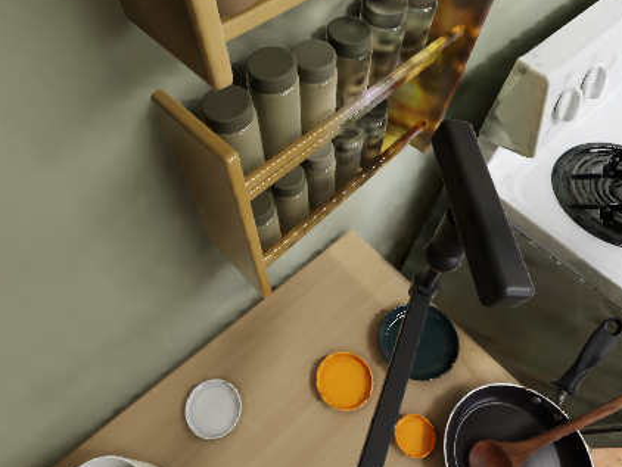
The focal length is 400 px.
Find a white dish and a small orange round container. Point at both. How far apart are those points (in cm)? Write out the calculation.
White dish: at (221, 416), depth ≈ 62.0 cm
Small orange round container: at (416, 441), depth ≈ 60.2 cm
Offset across the image ≈ 29.5 cm
Depth offset = 62.0 - 60.2 = 1.8 cm
Total distance = sqrt(offset across the image^2 + depth offset^2) = sqrt(29.5^2 + 1.8^2) = 29.6 cm
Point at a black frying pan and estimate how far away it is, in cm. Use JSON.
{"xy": [506, 413], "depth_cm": 61.9}
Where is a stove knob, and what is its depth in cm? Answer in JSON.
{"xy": [568, 111], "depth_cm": 61.2}
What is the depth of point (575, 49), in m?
0.585
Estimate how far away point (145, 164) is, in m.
0.342
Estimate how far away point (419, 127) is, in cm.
51.0
